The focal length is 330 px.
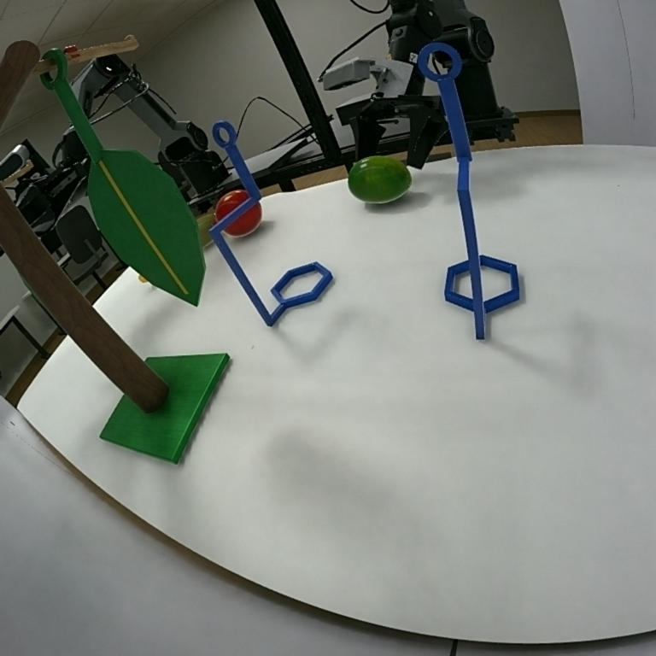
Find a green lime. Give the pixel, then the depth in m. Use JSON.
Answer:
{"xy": [371, 176], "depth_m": 0.373}

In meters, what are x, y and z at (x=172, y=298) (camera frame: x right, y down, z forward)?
(-0.230, -0.043, 0.453)

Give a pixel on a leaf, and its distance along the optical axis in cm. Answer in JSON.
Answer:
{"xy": [162, 246], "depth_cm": 17.4}

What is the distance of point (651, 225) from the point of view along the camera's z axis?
206 mm

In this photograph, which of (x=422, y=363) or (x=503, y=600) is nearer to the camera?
(x=503, y=600)

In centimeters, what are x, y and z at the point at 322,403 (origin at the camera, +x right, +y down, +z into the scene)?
(-0.4, 5.1, 21.9)

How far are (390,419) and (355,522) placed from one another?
6.4 centimetres

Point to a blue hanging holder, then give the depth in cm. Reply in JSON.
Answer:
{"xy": [244, 283], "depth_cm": 27.1}

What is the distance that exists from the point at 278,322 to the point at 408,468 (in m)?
0.186

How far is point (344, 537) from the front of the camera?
5.82 inches

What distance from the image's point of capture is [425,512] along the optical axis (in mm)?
143

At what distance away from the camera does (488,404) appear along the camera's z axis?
0.172 m

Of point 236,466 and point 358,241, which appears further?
point 358,241

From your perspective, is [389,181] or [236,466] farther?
[389,181]

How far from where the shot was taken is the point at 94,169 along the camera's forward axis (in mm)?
141

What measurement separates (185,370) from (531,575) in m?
0.303

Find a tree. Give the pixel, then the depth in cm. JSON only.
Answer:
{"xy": [155, 387], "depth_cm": 26.1}

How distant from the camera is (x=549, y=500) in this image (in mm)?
120

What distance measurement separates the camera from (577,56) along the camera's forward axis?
0.540 m

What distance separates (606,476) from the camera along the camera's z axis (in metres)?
0.113

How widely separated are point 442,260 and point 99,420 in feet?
1.298
